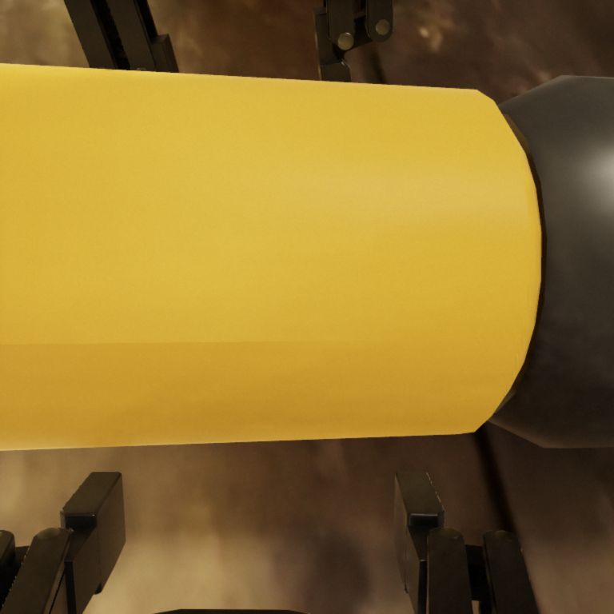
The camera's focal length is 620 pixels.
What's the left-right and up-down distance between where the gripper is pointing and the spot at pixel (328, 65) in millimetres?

Right 17 millimeters, then up 106 millimeters

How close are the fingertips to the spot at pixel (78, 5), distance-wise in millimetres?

132 millimeters

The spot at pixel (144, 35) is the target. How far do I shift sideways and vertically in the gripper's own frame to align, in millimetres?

Left 31 millimeters, then up 113 millimeters

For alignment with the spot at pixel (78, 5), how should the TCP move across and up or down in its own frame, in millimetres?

Left 46 millimeters, then up 119 millimeters

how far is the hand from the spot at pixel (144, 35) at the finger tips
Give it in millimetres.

123 millimeters

